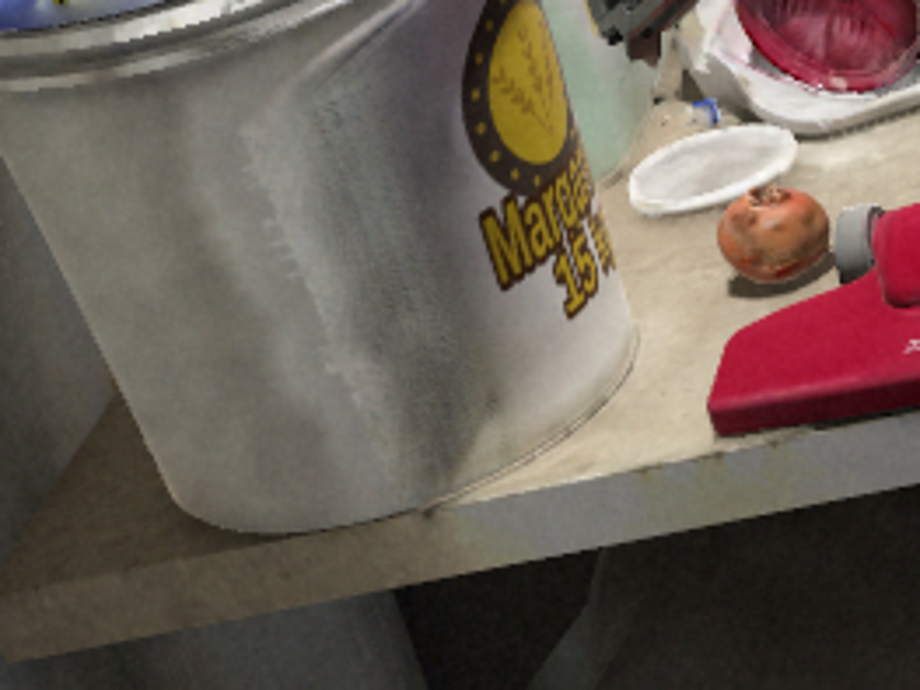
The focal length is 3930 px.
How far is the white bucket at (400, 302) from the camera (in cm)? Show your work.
Real size ≈ 23.7 cm
Edges: (70, 289), (577, 122)
Size in the image = sqrt((577 - 70)^2 + (289 - 122)^2) = 534 px
Distance from the camera = focal length * real size / size in the image = 3930 * 23.7 / 534 = 174.4 cm
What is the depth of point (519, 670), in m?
2.27
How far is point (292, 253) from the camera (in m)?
1.68
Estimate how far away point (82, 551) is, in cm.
180.0
